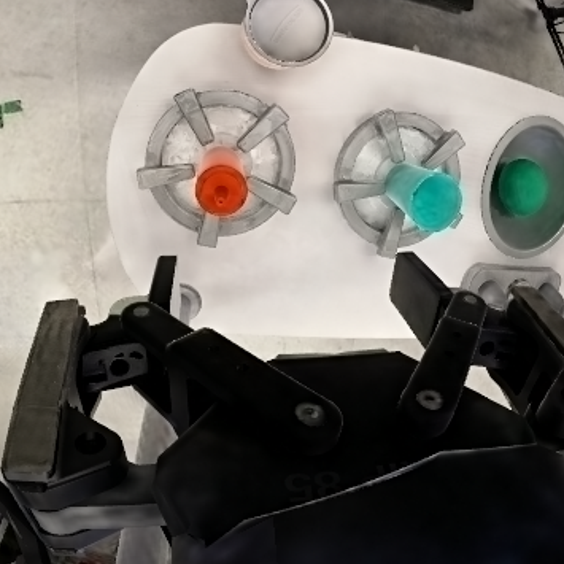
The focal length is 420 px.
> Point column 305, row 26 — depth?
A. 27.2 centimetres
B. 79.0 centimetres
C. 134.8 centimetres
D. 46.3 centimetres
A
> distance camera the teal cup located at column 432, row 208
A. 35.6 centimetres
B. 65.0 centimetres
A
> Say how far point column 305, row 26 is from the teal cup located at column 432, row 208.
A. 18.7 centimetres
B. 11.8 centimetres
A
